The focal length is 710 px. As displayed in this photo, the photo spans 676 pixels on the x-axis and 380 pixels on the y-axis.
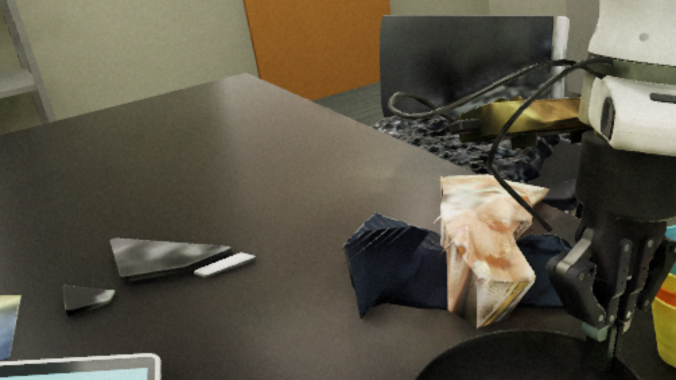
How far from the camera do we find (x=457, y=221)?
35.11 inches

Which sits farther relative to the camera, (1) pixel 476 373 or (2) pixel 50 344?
(2) pixel 50 344

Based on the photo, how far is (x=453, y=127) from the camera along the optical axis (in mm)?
477

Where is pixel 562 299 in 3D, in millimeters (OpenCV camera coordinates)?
(159, 78, 481)

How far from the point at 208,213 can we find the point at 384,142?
38.3 cm

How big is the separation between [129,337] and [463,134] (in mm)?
598

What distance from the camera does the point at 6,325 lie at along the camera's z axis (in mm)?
1008

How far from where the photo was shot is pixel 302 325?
887 millimetres

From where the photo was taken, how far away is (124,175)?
146.1cm

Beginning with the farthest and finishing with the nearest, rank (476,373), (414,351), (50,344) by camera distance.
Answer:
(50,344)
(414,351)
(476,373)

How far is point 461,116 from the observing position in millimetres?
497

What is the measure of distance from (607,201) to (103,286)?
2.650ft

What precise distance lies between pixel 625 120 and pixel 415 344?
48.9cm

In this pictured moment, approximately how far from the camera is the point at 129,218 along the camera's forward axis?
1.27 meters

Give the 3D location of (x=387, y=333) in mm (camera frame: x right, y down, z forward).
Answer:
(61, 171, 840)

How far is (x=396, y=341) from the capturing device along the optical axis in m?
0.82

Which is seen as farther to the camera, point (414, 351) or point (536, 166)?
point (536, 166)
